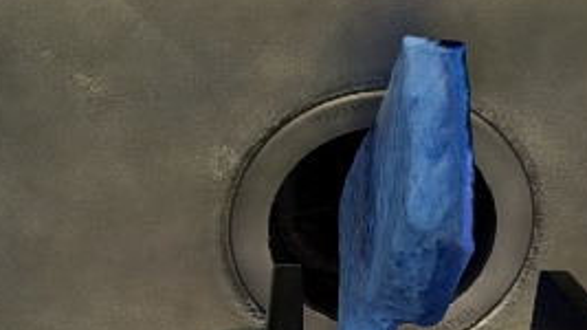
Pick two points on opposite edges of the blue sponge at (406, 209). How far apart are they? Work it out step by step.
True size ≈ 7.9 cm
Edges: (405, 321), (410, 35)
Apparent size = √((410 - 405)² + (321 - 35)²) = 286 px
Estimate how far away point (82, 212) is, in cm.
25.5
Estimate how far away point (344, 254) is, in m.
0.27
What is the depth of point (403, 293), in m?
0.19
